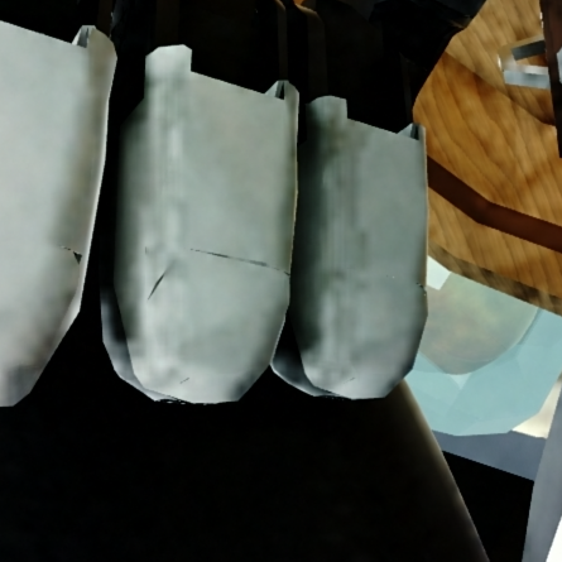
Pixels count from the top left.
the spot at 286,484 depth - 93 millimeters
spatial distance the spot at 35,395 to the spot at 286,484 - 33 millimeters
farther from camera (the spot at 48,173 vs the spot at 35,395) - the spot at 35,395
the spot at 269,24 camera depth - 81 millimeters
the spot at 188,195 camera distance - 63 millimeters
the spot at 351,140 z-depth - 78 millimeters
